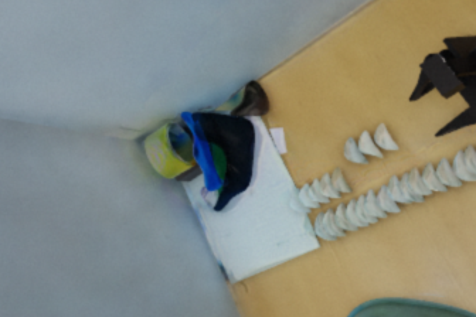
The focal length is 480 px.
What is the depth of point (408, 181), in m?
0.669
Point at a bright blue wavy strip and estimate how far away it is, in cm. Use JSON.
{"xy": [210, 174], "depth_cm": 78.3}
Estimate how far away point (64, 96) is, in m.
0.648
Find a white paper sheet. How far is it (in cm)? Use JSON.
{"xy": [261, 218], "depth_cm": 80.0}
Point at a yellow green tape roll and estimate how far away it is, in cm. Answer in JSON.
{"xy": [165, 150], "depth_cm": 77.8}
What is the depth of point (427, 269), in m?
0.660
